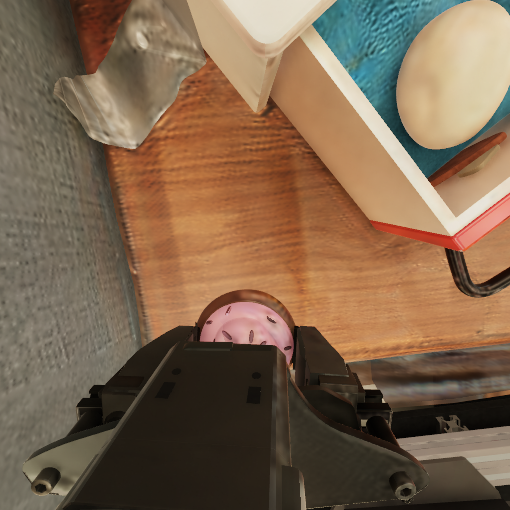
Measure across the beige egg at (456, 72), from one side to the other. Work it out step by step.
True size: about 4.3 cm
Opposite edges: (408, 49), (503, 96)
Size in pixels = sqrt((503 - 408)^2 + (96 - 49)^2) = 106 px
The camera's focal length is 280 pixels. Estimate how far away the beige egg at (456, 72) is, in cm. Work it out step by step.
Depth = focal length * true size / size in pixels = 280 * 4.3 / 106 = 11.4 cm
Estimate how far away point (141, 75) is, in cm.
18.0
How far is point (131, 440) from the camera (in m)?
0.040
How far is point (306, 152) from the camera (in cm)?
18.8
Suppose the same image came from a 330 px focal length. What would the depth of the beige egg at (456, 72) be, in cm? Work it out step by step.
Depth = focal length * true size / size in pixels = 330 * 4.3 / 106 = 13.4 cm
